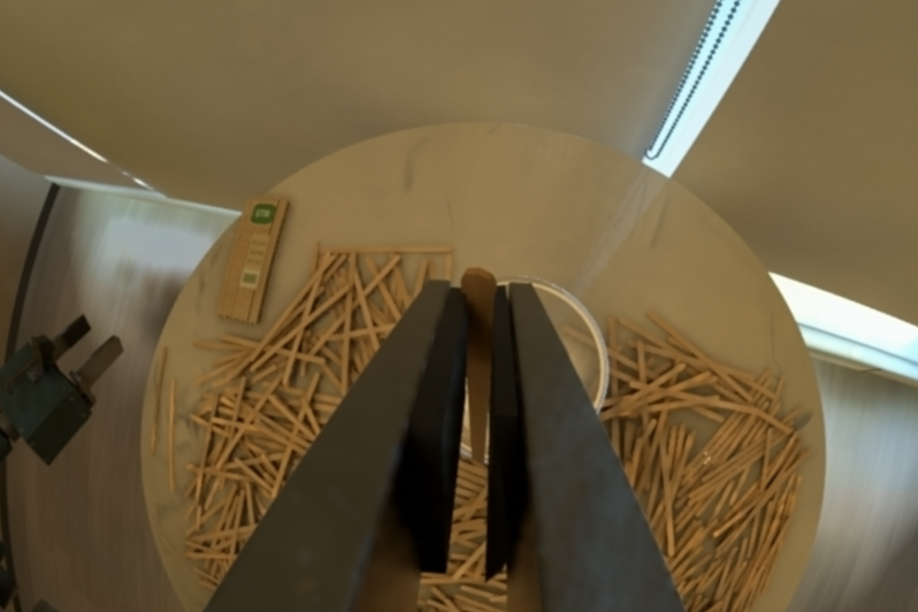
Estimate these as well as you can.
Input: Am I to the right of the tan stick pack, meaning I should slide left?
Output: Yes.
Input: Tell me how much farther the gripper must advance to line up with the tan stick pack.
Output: 0.323 meters.
